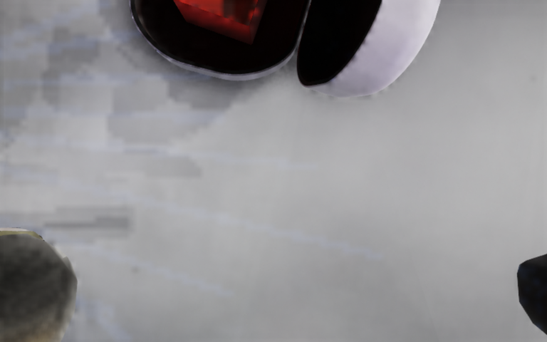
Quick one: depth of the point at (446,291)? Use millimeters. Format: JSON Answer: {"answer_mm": 204}
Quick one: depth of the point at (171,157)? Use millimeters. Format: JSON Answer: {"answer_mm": 203}
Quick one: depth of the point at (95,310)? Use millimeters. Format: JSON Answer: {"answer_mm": 205}
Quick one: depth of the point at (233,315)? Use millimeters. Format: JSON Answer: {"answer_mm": 205}
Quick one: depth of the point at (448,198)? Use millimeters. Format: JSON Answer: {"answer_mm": 203}
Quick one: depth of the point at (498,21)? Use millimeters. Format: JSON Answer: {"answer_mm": 201}
